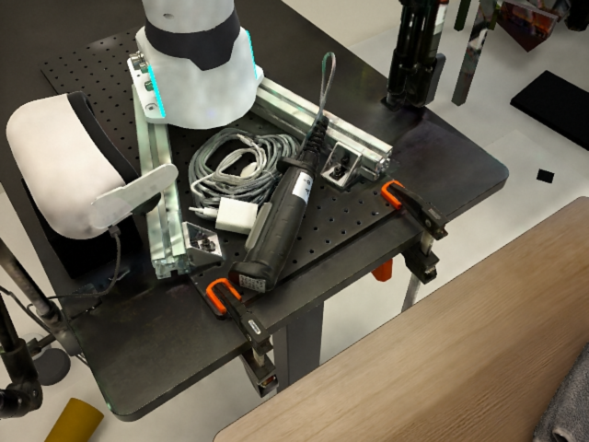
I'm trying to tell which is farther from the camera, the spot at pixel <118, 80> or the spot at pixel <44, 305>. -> The spot at pixel <118, 80>
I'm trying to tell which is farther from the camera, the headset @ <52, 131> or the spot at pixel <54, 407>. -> The spot at pixel <54, 407>
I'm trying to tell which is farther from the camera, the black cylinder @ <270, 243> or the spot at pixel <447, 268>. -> The spot at pixel <447, 268>
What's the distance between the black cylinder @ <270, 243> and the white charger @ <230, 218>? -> About 74 millimetres
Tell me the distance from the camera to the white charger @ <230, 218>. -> About 651 millimetres
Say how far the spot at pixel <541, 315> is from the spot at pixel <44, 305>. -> About 581 millimetres
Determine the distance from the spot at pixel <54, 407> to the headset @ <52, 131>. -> About 978 millimetres
